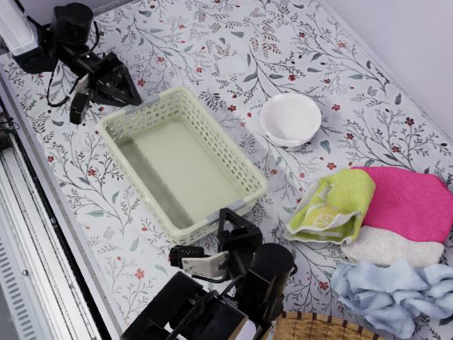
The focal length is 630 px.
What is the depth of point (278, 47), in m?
1.401
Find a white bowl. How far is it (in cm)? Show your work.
Location: (296, 124)
Opposite edges: (270, 98), (310, 138)
Apparent span = sqrt((310 - 270)**2 + (138 - 98)**2) = 57 px
Actual span ~ 11.6 cm
Distance = focal length * actual span / apparent span = 630 * 11.6 / 57 = 128.2 cm
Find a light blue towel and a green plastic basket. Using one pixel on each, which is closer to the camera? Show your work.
Light blue towel: at (375, 300), depth ~ 101.5 cm
Green plastic basket: at (194, 169), depth ~ 121.4 cm
Depths: 101.5 < 121.4
Answer: light blue towel
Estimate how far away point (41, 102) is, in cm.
135.8
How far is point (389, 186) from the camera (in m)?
1.151
